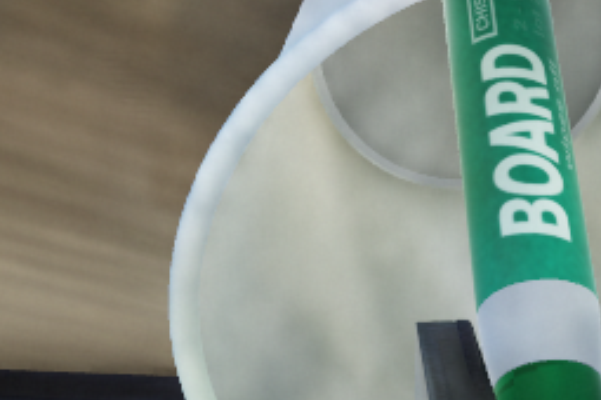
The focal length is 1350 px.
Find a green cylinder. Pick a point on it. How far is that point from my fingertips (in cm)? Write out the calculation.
Where the fingertips would meet: at (552, 387), depth ~ 17.1 cm
Green cylinder: at (545, 309), depth ~ 18.0 cm
Ahead = object depth - fingertip depth = 18.0 - 17.1 = 0.9 cm
Right of the fingertips ~ 0.0 cm
Down from the fingertips ~ -0.9 cm
Straight-line distance = sqrt(ahead**2 + right**2 + down**2) = sqrt(0.9**2 + 0.0**2 + (-0.9)**2) = 1.3 cm
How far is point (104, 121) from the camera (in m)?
0.259
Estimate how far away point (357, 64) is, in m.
0.248
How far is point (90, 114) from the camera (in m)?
0.259
